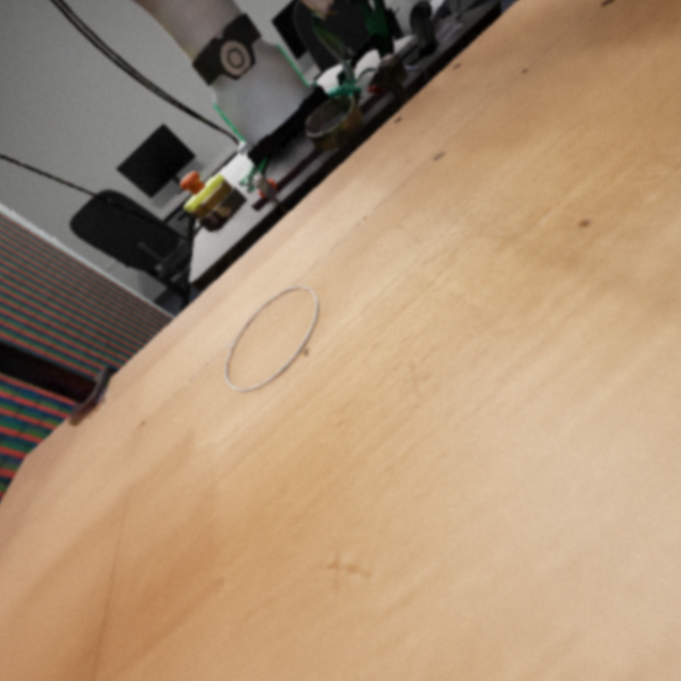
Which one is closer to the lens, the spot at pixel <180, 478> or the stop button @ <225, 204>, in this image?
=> the spot at pixel <180, 478>
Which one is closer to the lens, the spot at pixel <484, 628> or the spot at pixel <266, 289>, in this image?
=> the spot at pixel <484, 628>
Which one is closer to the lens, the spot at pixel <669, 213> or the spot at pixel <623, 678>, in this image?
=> the spot at pixel <623, 678>
